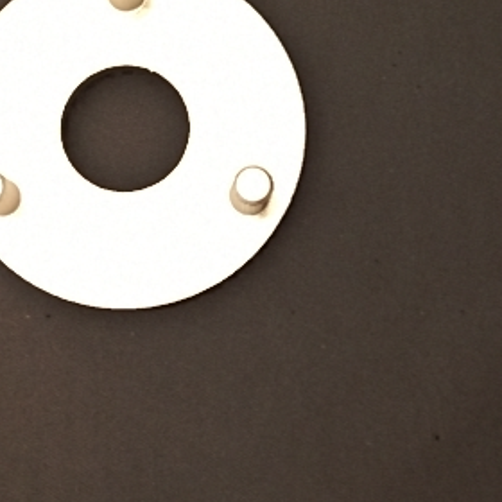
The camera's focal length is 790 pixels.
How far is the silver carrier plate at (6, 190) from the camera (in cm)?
30.6
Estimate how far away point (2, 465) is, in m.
0.297
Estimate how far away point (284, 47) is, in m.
0.316
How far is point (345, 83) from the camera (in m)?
0.312
